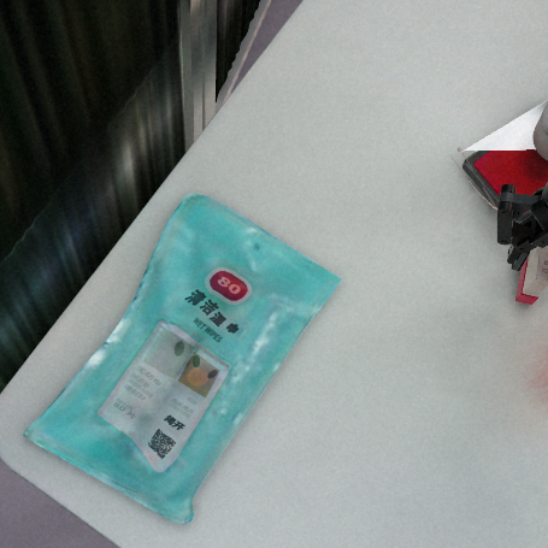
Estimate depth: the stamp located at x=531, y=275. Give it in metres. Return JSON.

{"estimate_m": 1.05}

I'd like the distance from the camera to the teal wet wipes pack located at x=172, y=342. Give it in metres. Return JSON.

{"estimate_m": 1.04}

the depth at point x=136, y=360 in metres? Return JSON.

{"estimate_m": 1.03}

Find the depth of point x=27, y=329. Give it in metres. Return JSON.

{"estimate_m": 1.56}

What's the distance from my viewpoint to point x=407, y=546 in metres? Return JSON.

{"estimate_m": 1.02}

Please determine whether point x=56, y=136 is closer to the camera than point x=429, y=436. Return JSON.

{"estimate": false}

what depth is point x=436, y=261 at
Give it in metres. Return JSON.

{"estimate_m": 1.11}

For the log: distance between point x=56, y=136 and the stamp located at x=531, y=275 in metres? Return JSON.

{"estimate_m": 0.53}

